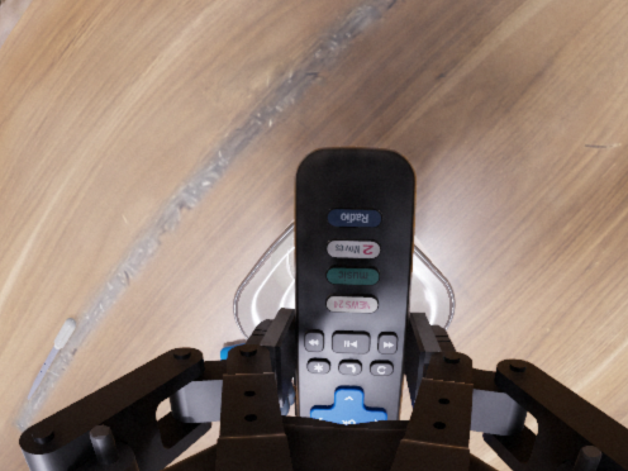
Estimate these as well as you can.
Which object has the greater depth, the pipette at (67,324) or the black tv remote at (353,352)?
The pipette
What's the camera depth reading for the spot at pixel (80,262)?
33.0 centimeters
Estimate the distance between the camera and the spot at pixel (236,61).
28.6 centimeters
